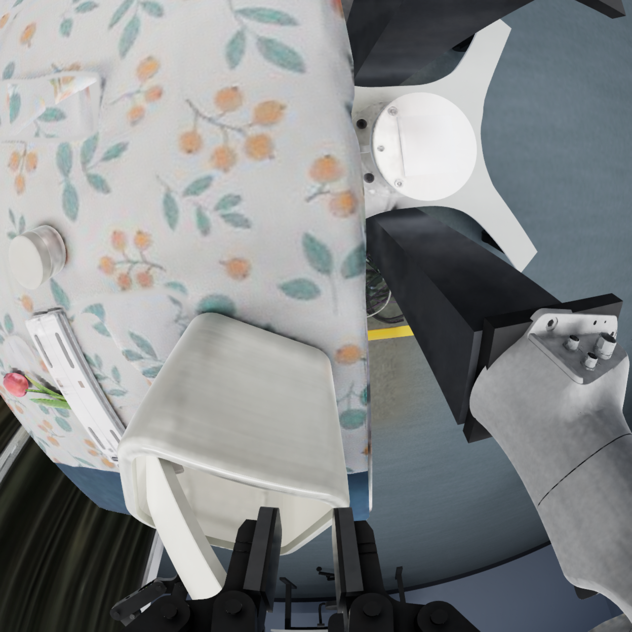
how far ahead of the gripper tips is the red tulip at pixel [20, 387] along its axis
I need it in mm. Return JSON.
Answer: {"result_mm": 176}
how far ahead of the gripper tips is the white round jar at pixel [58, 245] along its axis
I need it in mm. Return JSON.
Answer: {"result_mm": 153}
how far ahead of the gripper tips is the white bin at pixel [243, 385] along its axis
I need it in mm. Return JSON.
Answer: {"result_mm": 107}
